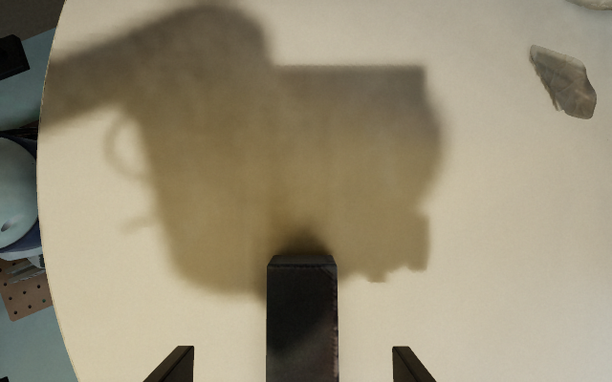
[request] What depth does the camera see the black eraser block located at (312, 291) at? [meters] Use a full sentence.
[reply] Along the camera's viewing axis, the black eraser block located at (312, 291) is 0.151m out.
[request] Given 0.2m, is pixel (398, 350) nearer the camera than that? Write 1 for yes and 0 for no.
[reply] 1
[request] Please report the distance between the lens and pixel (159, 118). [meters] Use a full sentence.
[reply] From the viewpoint of this photo, pixel (159, 118) is 0.187m away.
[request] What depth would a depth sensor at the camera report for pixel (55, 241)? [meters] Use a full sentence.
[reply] Pixel (55, 241) has a depth from the camera of 0.183m.
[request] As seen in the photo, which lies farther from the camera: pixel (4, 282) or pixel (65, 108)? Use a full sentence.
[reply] Comparing pixel (4, 282) with pixel (65, 108), the object at greater depth is pixel (4, 282).
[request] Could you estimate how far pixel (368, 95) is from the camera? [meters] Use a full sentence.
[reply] Pixel (368, 95) appears at a camera distance of 0.186m.
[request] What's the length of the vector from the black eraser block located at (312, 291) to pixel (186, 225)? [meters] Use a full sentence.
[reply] The black eraser block located at (312, 291) and pixel (186, 225) sit about 0.114m from each other.
